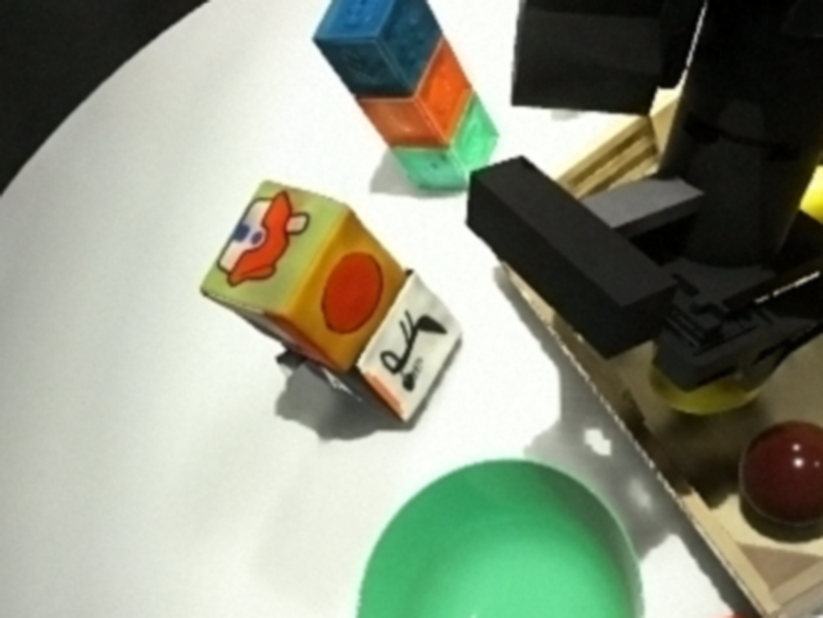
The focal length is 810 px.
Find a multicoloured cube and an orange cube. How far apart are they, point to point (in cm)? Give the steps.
Multicoloured cube: pixel (300, 273), depth: about 45.2 cm
Orange cube: pixel (431, 112), depth: about 56.6 cm
Gap across the image: about 15.3 cm
Depth gap = 56.6 - 45.2 = 11.4 cm
Straight-line distance = sqrt(gap across the image^2 + depth gap^2) = sqrt(15.3^2 + 11.4^2) = 19.1 cm
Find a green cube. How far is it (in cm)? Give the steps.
Location: (465, 152)
Edges: (411, 180), (493, 124)
Span in pixels = sqrt((493 - 411)^2 + (180 - 124)^2) = 99 px
True span: about 7.6 cm
Distance from the camera = focal length * true span / span in pixels = 810 * 7.6 / 99 = 62.2 cm
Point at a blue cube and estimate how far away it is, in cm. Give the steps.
Location: (367, 11)
Edges: (326, 7), (431, 57)
Span in pixels = sqrt((431 - 326)^2 + (57 - 7)^2) = 116 px
True span: about 7.6 cm
Distance from the camera = focal length * true span / span in pixels = 810 * 7.6 / 116 = 53.1 cm
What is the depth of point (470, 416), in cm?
55.2
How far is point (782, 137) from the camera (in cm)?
28.4
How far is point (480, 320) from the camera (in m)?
0.579
